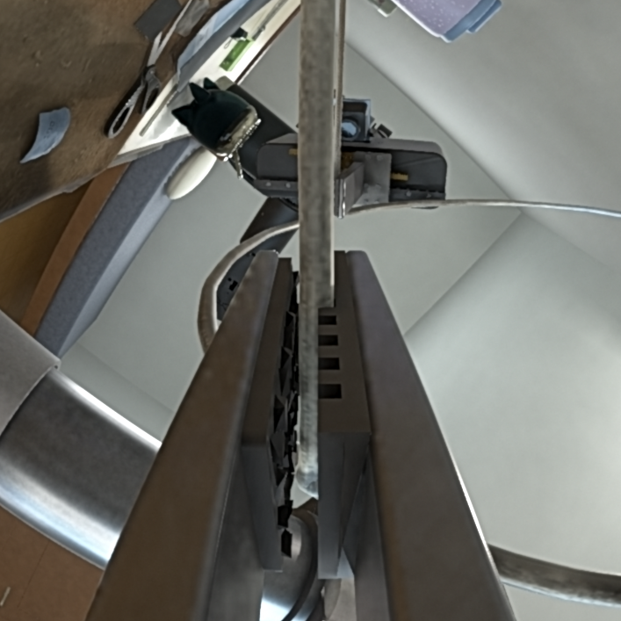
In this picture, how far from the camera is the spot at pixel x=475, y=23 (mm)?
376 millimetres
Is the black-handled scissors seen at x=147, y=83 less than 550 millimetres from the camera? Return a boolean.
true
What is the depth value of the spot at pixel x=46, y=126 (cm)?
28.1 centimetres
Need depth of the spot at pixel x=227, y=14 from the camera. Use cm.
45.7 centimetres
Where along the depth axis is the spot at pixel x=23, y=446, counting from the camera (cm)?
32.2 centimetres
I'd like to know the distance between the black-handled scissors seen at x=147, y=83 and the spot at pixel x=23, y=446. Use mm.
380 millimetres
